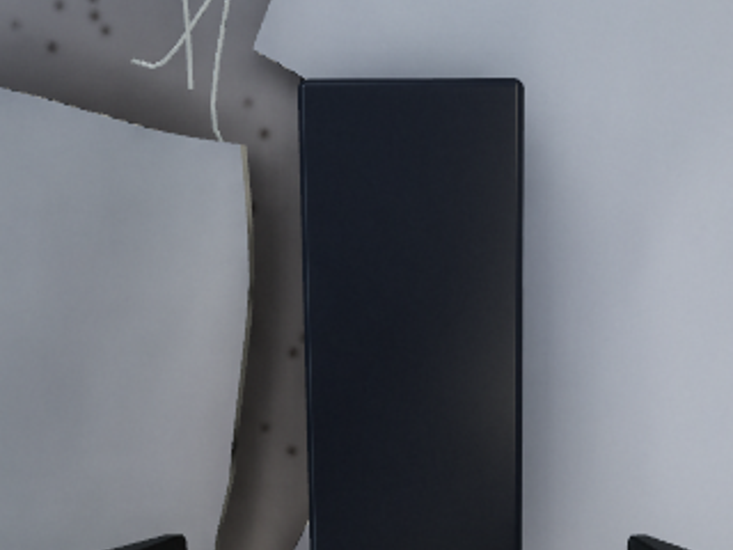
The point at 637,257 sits 0.11 m from the camera.
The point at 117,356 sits 0.13 m from the camera.
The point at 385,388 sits 0.10 m from the camera.
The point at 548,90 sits 0.11 m from the camera.
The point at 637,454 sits 0.12 m from the camera.
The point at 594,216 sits 0.11 m from the camera.
